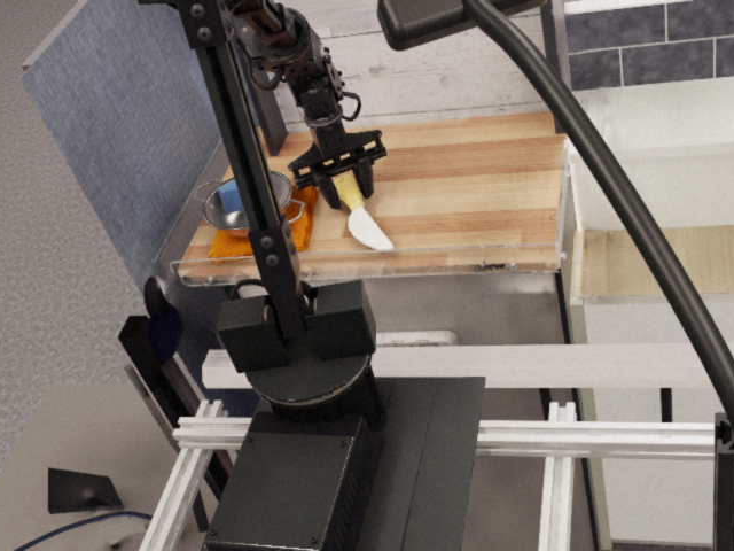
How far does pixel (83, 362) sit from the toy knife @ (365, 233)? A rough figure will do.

around 43 inches

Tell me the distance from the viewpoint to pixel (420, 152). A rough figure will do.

around 40 inches

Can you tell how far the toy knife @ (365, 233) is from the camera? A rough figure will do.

around 36 inches

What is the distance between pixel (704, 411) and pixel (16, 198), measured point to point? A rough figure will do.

around 74 inches

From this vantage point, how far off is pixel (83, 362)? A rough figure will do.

around 72 inches

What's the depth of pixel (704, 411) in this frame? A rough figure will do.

around 40 inches

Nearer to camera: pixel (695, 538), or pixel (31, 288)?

pixel (695, 538)

